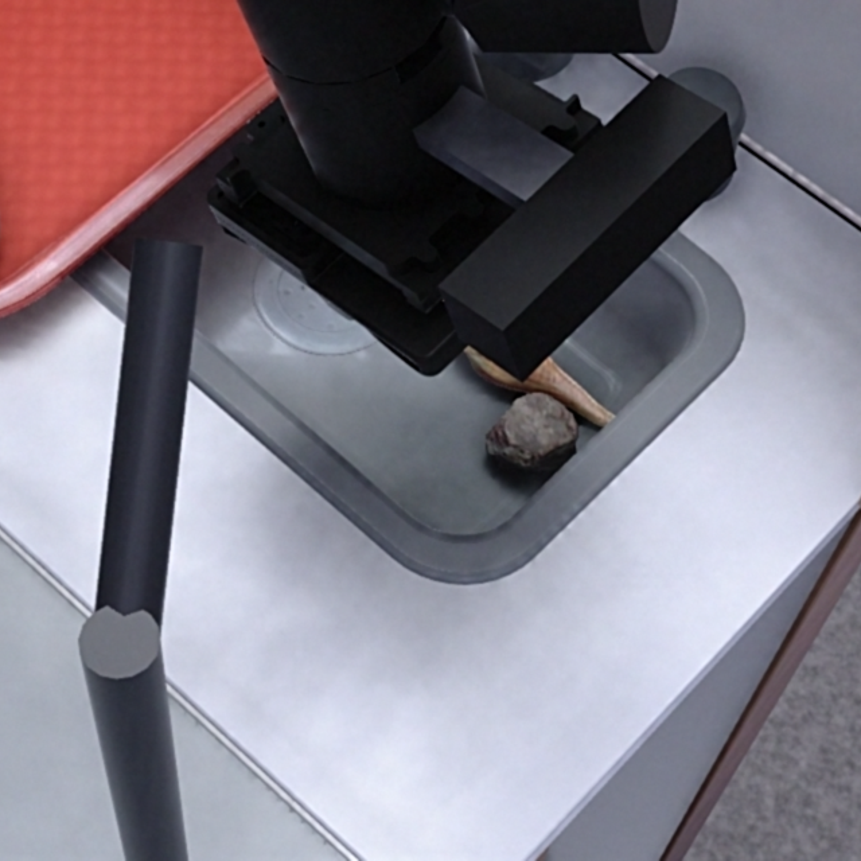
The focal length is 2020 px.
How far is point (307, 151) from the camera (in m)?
0.595
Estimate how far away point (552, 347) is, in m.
0.552
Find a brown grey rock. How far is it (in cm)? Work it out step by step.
Pixel: (545, 424)
Opposite edges: (504, 468), (564, 407)
Apparent size = √((564 - 504)² + (468 - 407)²) = 86 px
True size ≈ 3.4 cm
Distance from the camera = focal length · true size / apparent size = 2020 · 3.4 / 86 = 79.9 cm
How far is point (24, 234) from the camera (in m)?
0.753
